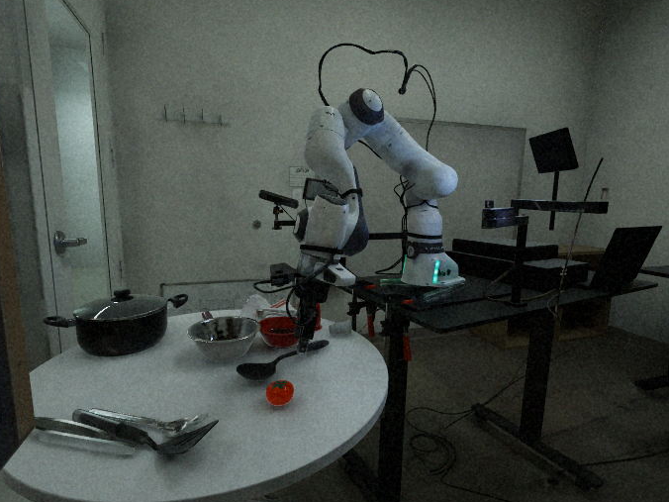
sensor-to-black pot at pixel (112, 334) distance ... 0.93 meters
the silver bowl at pixel (239, 326) distance from lens ... 1.06 meters
3D distance between the cookware at pixel (132, 304) and the black pot at pixel (112, 334) ... 0.10 meters
the cookware at pixel (132, 304) range from camera ... 1.00 meters
3D dist the silver bowl at pixel (239, 326) to the spot at (166, 430) ... 0.43 meters
